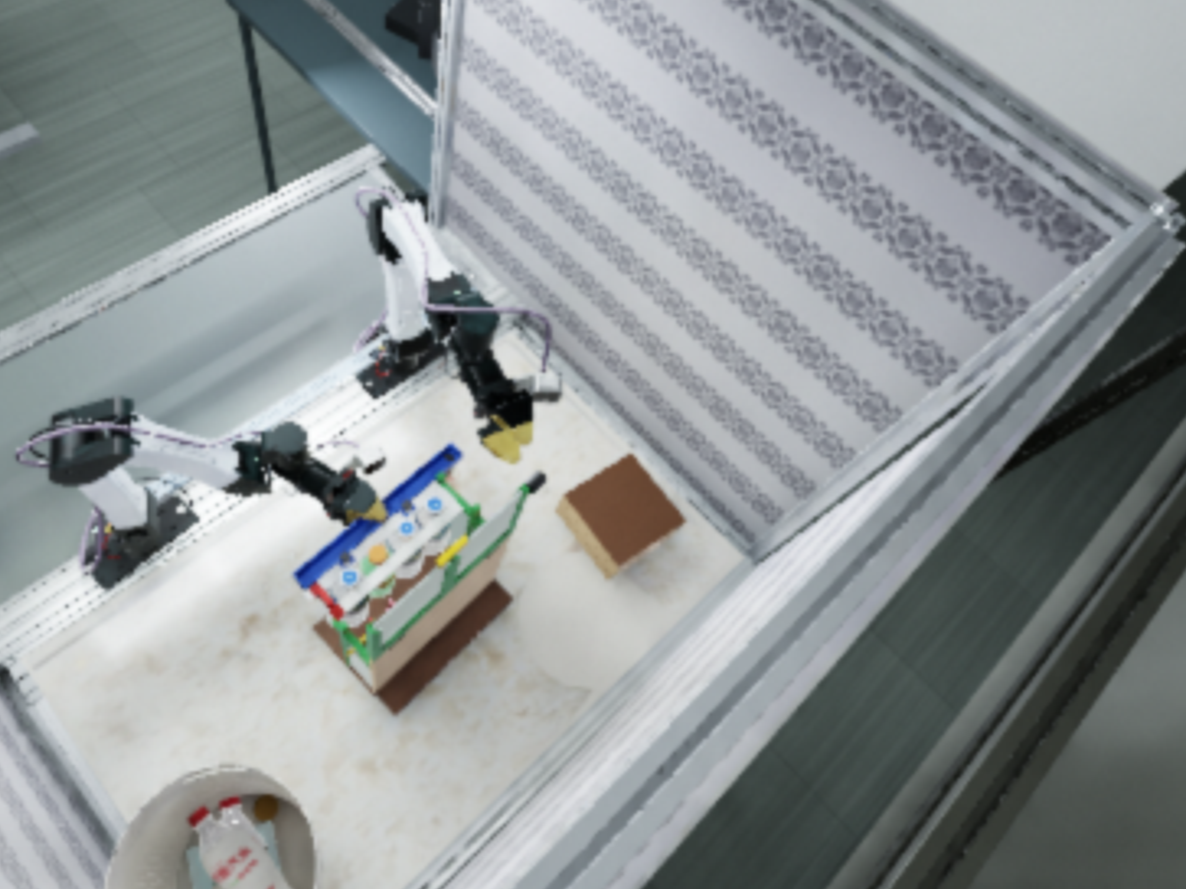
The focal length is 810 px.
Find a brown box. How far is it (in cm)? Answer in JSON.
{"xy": [638, 521], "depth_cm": 151.5}
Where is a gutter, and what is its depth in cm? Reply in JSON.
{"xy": [445, 459], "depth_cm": 137.0}
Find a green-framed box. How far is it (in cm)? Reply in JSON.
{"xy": [436, 638], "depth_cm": 141.1}
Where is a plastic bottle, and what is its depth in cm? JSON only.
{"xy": [220, 841], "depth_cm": 118.7}
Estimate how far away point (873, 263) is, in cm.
107.9
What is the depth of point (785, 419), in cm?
138.8
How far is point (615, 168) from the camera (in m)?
1.348
